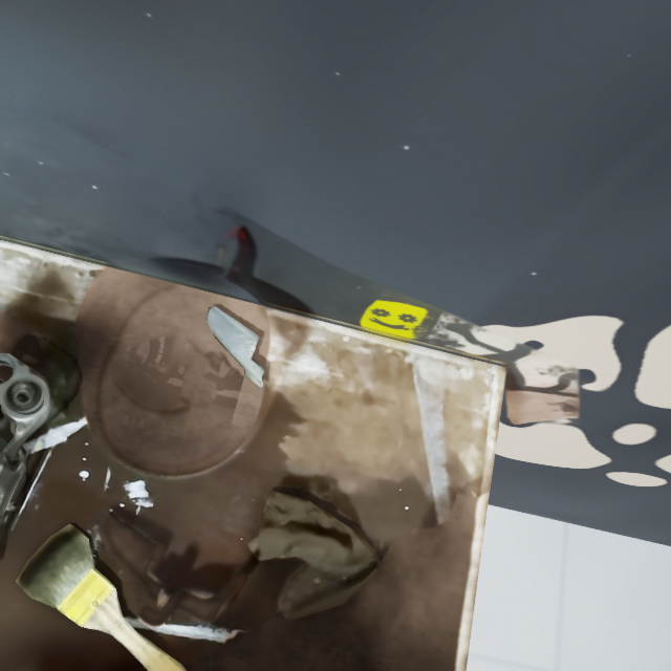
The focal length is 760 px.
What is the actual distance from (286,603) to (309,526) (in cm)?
7.6

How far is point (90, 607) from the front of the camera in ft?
2.310

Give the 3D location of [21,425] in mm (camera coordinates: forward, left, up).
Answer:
(691, 284, -81)

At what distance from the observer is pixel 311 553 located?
0.759 metres

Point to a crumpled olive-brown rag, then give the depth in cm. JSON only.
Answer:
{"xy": [331, 564], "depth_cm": 75.7}

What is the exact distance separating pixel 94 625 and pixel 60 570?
0.196 ft

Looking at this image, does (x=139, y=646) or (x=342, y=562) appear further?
(x=342, y=562)

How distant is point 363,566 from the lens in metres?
0.771

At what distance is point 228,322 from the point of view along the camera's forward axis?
82.5 cm

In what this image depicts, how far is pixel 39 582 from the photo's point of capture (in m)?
0.708

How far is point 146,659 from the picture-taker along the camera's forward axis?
692mm

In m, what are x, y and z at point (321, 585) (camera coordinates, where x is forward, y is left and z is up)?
(0.756, 0.014, -0.248)

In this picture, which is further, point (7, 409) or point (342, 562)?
point (342, 562)

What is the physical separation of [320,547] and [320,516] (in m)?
0.031

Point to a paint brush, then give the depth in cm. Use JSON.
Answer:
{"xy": [89, 600], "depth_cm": 70.5}

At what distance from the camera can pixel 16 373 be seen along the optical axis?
0.703 meters

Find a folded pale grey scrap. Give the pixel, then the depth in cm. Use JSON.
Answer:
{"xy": [220, 324], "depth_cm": 82.4}

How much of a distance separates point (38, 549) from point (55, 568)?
0.025 meters

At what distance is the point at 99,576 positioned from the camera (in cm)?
71.0
